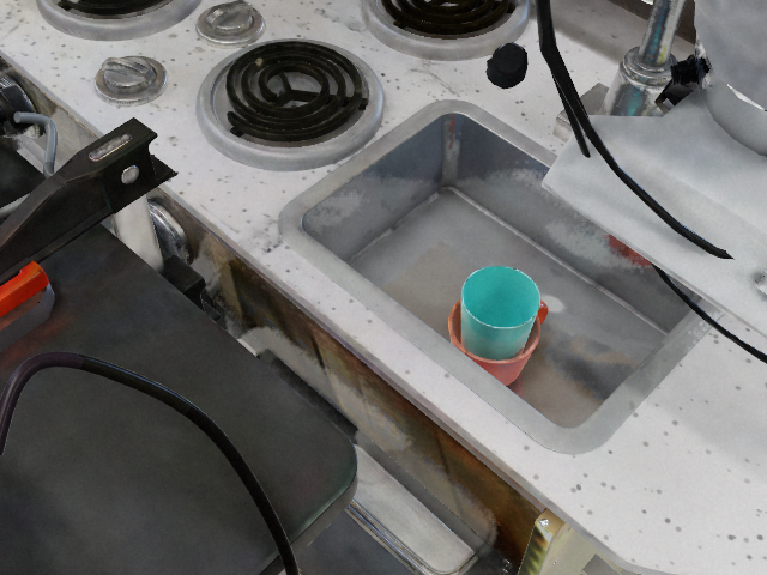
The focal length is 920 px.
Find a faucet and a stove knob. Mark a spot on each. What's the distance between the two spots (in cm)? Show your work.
Faucet: at (662, 48), depth ≈ 56.8 cm
Stove knob: at (120, 74), depth ≈ 66.8 cm
Offset in the image plane ≈ 36.3 cm
Depth offset = 66.8 − 56.8 = 10.0 cm
Straight-line distance = √(offset in the image plane² + depth offset²) = √(36.3² + 10.0²) = 37.7 cm
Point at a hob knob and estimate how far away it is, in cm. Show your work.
Position in the image: (223, 20)
Opposite edges: (205, 24), (250, 14)
Size in pixels = √((250 − 205)² + (24 − 14)²) = 46 px
Real size ≈ 3.6 cm
Depth = focal length × real size / size in pixels = 920 × 3.6 / 46 = 72.0 cm
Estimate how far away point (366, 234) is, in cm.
66.5
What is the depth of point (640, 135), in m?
0.380
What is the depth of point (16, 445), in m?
0.340
